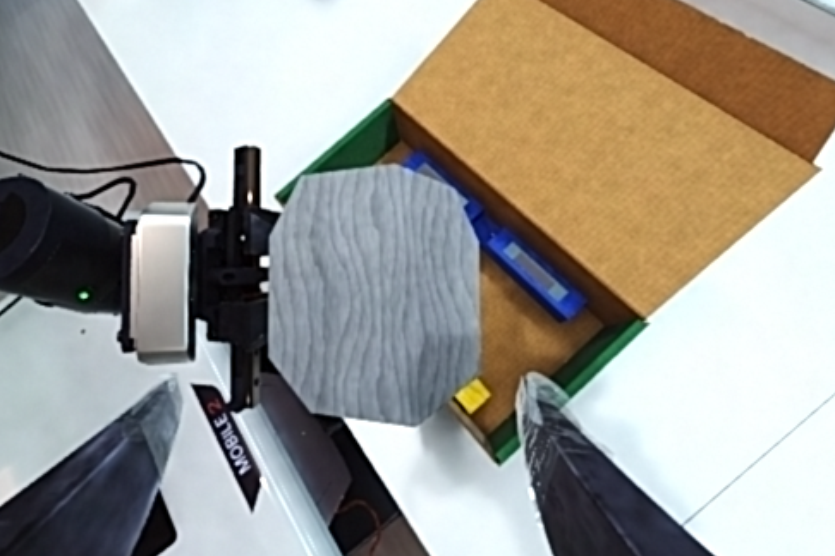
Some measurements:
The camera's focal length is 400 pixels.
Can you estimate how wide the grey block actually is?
7.4 cm

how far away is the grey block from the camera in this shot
14.2 cm

